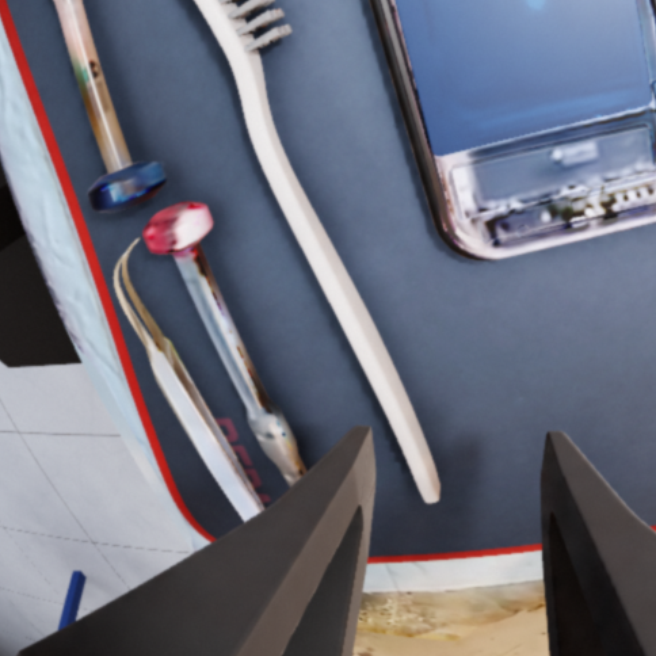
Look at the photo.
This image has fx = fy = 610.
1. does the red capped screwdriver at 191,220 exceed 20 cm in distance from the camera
no
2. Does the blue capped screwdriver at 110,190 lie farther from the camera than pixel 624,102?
yes
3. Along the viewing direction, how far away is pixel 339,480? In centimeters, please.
approximately 8.8 cm
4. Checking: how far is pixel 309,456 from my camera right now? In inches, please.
approximately 7.0 in
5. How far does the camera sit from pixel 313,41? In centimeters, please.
approximately 11.6 cm
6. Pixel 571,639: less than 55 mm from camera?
no
